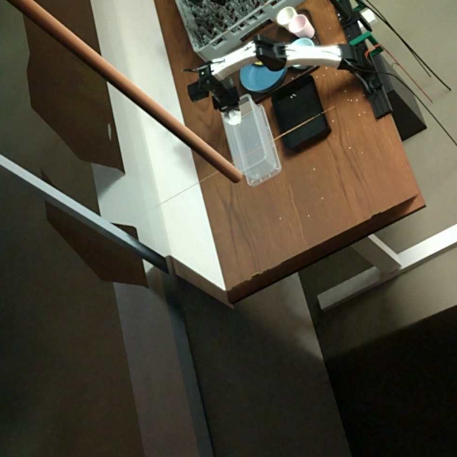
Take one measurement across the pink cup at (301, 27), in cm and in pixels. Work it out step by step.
True size ≈ 10.2 cm
Edge pixels: (292, 18), (311, 37)
Size in the image = sqrt((311 - 292)^2 + (37 - 18)^2) = 27 px
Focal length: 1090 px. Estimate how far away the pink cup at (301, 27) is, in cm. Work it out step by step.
Depth = focal length * true size / size in the image = 1090 * 10.2 / 27 = 411.8 cm
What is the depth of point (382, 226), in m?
3.71
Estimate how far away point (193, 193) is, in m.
4.15
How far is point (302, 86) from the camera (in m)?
4.12
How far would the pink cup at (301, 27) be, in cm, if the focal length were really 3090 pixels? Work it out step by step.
Depth = focal length * true size / size in the image = 3090 * 10.2 / 27 = 1167.3 cm
